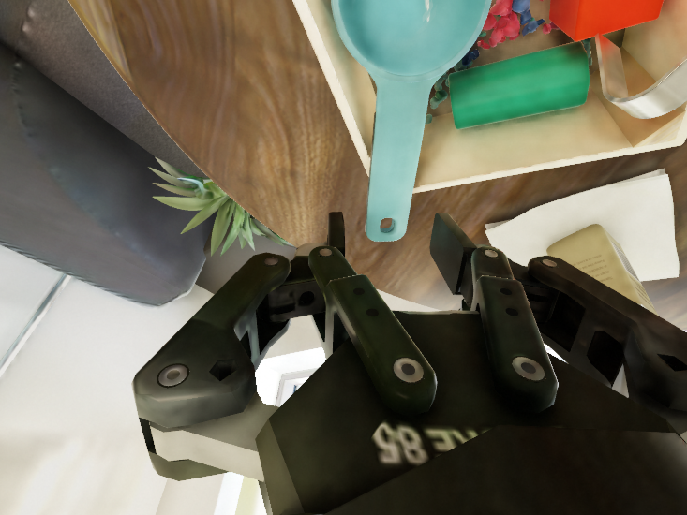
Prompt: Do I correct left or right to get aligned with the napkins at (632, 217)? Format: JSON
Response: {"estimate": "right"}

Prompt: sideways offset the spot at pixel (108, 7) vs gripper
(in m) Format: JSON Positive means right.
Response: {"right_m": -0.142}

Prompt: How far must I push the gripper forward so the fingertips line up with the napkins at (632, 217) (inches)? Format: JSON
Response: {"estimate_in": 2.6}

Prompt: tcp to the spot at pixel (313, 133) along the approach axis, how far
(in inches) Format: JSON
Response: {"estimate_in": 3.2}

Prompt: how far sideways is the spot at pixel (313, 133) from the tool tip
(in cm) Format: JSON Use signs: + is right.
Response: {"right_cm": -3.7}

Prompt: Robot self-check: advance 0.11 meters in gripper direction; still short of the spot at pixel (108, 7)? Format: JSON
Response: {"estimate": false}

